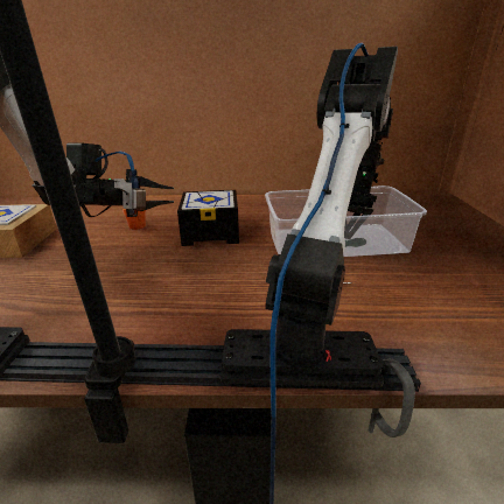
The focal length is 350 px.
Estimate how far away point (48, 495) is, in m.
1.05
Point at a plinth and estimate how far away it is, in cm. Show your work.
Pixel: (198, 219)
Opposite edges: (178, 219), (237, 216)
Apparent span = √((237 - 178)² + (219 - 216)²) = 59 px
Real span ≈ 13.5 cm
Depth = focal length × real span / apparent span = 350 × 13.5 / 59 = 80.1 cm
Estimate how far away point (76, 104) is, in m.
1.07
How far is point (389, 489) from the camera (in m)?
1.03
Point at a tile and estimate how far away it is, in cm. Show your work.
Pixel: (200, 198)
Opposite edges: (184, 200), (233, 200)
Apparent span = 233 - 184 = 49 px
Real span ≈ 11.9 cm
Depth = focal length × real span / apparent span = 350 × 11.9 / 49 = 85.0 cm
